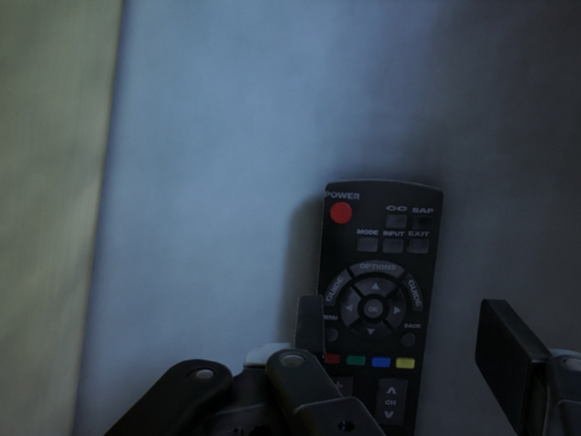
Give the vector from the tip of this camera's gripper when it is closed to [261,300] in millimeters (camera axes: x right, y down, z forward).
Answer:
(-46, 4, 83)

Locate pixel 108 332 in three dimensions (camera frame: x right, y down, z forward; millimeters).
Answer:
(-83, 52, 258)

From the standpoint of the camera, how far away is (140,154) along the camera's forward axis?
23.5cm

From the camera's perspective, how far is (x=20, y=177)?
167mm

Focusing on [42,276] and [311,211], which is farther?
[311,211]

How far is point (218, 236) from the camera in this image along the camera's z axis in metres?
0.243

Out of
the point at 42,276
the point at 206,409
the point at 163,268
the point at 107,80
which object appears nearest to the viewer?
the point at 206,409

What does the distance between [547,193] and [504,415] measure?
10.9 centimetres

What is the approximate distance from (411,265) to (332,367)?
5.4 cm

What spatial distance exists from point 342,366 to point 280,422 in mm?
119

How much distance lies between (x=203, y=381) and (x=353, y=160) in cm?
14.0

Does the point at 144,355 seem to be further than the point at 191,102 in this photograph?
Yes

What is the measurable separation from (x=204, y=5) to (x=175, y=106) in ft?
0.137

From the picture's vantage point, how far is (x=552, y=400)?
106 millimetres

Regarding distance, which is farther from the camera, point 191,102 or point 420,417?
point 420,417

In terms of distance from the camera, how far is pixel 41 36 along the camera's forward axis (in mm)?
162

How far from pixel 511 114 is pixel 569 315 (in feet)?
0.317

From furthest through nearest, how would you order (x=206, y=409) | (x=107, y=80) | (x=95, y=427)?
(x=95, y=427) → (x=107, y=80) → (x=206, y=409)

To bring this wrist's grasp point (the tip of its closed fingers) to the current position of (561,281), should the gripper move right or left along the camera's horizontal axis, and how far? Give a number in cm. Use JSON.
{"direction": "right", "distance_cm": 8.8}

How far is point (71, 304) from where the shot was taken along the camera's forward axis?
234 millimetres

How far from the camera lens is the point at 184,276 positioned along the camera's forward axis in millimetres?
249

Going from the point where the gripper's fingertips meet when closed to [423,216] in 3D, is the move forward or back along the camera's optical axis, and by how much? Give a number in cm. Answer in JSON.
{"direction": "forward", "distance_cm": 4.8}

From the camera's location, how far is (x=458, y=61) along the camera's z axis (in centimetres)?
22.0

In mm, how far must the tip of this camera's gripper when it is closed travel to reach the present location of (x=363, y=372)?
71

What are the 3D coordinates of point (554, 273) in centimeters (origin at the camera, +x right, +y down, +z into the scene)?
(11.7, 2.5, 24.1)

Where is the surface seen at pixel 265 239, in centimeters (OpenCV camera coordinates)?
(-1.1, 0.9, 24.3)

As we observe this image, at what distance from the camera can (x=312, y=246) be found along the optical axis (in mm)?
243
